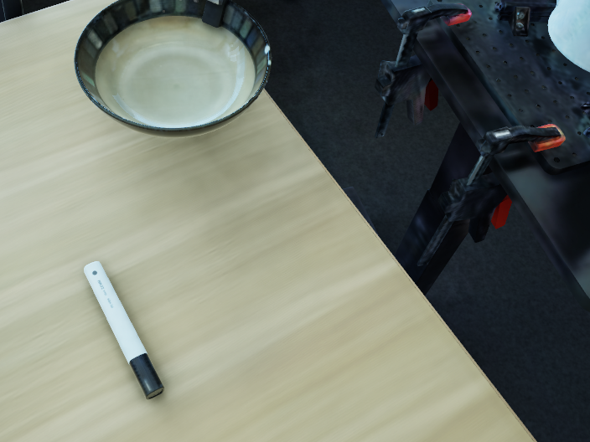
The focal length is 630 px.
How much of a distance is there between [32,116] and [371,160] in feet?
3.523

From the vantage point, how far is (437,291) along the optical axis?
4.828 ft

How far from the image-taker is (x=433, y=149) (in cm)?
168.9

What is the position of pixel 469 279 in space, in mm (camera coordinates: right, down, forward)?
(408, 136, 1498)

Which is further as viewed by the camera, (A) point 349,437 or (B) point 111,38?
(B) point 111,38

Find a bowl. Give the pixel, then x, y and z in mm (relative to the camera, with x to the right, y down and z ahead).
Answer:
(146, 35), at (-167, -209, 700)

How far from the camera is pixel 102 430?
53.3 cm

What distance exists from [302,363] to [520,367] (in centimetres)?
96.6

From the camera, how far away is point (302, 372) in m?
0.580

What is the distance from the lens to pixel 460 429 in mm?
571

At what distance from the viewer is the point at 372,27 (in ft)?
6.262

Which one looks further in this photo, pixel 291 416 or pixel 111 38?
pixel 111 38

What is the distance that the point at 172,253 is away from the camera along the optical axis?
627 mm

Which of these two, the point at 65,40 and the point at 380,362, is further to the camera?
the point at 65,40

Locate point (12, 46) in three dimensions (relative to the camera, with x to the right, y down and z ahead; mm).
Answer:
(-341, -212, 746)

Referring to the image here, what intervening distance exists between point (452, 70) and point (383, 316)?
362 mm

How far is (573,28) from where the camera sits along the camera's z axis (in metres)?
0.762

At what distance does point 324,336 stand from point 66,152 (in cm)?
34.1

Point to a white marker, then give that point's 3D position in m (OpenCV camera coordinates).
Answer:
(116,320), at (-0.162, 0.090, 0.566)
